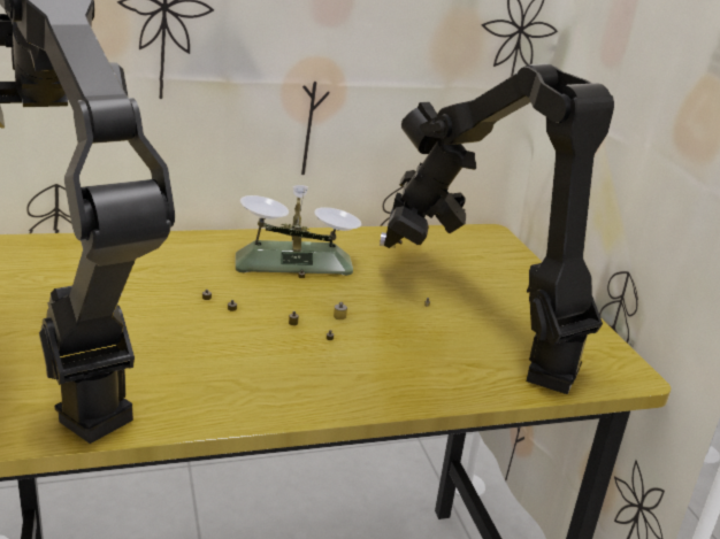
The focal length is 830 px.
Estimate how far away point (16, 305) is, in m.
1.21
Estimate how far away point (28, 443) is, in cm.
94.8
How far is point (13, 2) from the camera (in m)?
0.79
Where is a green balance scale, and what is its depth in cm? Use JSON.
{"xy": [247, 259], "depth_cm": 137.3}
